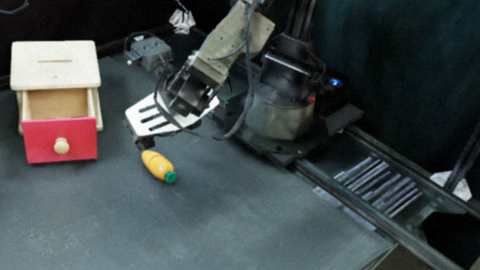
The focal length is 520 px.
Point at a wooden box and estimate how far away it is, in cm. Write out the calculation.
Pixel: (44, 67)
Edge pixels: (17, 102), (98, 99)
Size in the image = √((98 - 17)² + (102 - 99)²) = 81 px
Actual size ≈ 14.0 cm
Distance from the camera = focal length · actual size / size in the image = 520 · 14.0 / 81 = 89.9 cm
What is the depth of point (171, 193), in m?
0.896
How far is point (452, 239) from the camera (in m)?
1.052
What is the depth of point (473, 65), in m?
0.864
